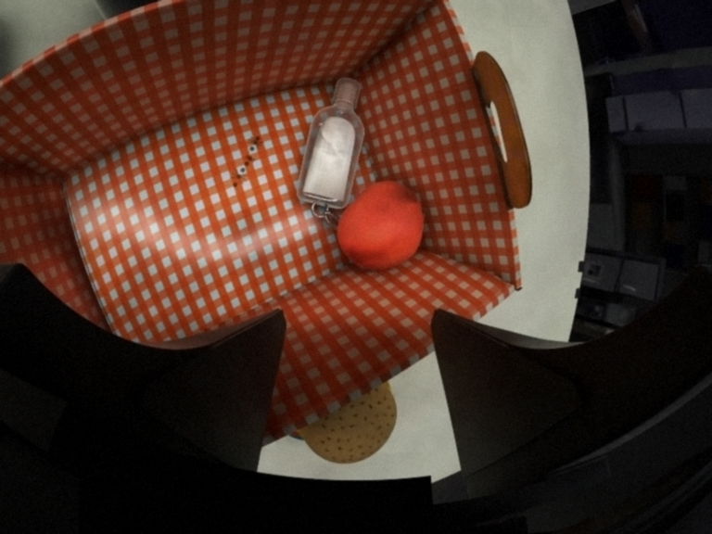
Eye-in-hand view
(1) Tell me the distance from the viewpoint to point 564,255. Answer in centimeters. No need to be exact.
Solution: Estimated at 37 cm.
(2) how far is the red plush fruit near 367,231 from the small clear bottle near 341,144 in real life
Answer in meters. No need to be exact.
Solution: Somewhere around 0.06 m.
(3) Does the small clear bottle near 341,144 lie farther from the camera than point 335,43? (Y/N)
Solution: Y
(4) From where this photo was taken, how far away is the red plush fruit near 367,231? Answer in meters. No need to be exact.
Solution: It's roughly 0.16 m from the lens.
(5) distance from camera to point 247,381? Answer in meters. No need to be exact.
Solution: The camera is 0.09 m from point 247,381.
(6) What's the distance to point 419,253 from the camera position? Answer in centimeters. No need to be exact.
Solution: That's 21 cm.
